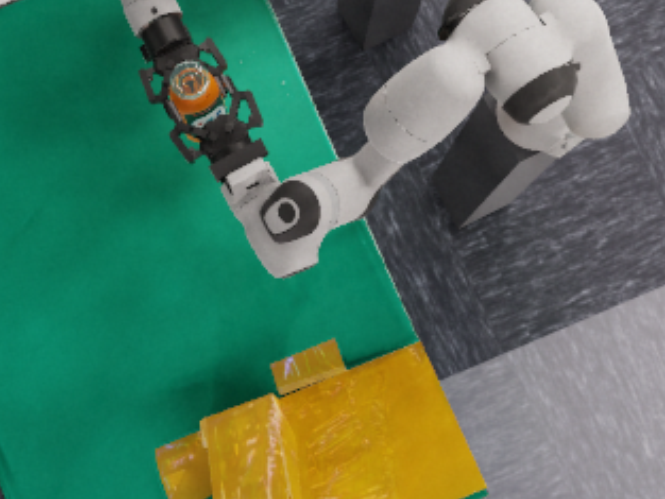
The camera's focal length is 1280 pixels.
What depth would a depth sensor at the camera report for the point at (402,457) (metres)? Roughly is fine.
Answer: 2.3
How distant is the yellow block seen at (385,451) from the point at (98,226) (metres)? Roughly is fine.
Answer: 0.7
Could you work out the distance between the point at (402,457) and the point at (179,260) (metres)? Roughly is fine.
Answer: 0.5
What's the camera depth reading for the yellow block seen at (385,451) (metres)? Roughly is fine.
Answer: 2.3
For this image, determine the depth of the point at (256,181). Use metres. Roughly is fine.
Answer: 2.0
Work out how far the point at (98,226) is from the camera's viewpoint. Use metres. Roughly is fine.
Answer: 2.3
